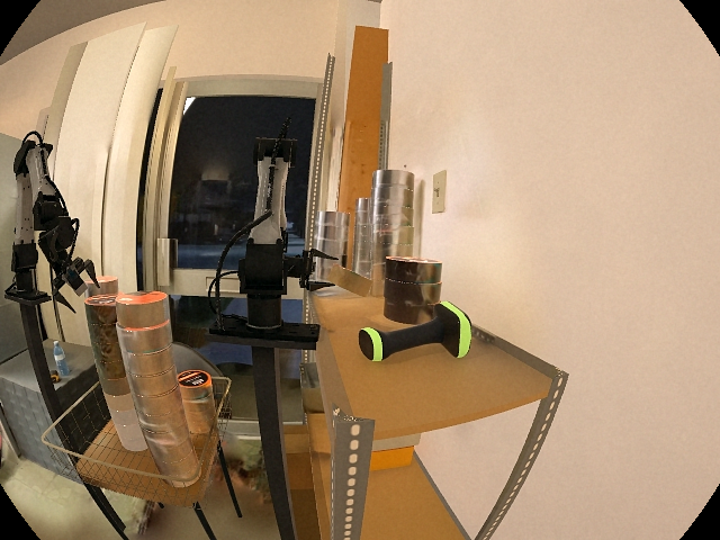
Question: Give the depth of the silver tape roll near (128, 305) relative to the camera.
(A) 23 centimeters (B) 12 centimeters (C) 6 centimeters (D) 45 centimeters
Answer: (D)

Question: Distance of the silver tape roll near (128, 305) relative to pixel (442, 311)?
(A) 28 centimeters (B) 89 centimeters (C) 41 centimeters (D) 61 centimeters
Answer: (D)

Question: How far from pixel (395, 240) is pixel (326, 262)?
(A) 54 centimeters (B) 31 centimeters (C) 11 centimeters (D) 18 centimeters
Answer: (B)

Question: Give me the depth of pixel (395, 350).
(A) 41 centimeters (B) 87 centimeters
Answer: (A)

